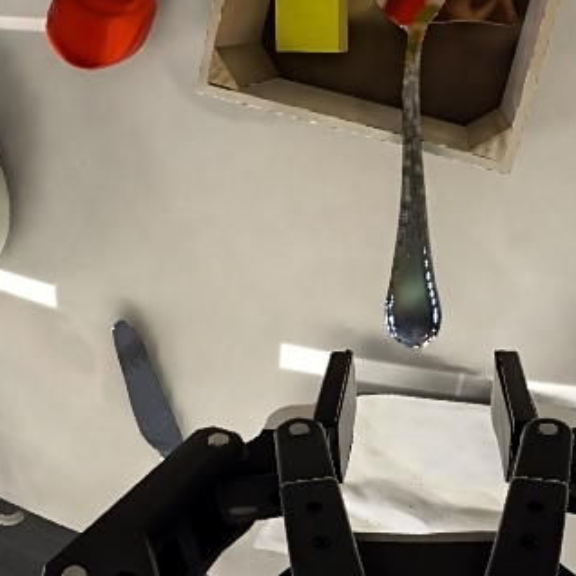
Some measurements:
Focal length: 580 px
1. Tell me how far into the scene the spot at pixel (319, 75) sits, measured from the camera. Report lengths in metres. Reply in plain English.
The camera is 0.266 m from the spot at pixel (319, 75).
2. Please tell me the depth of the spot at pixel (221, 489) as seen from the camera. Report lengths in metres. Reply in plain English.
Somewhere near 0.129 m.
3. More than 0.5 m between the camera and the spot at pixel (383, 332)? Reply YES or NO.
NO.
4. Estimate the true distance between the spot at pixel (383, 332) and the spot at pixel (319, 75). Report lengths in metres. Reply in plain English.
About 0.145 m.
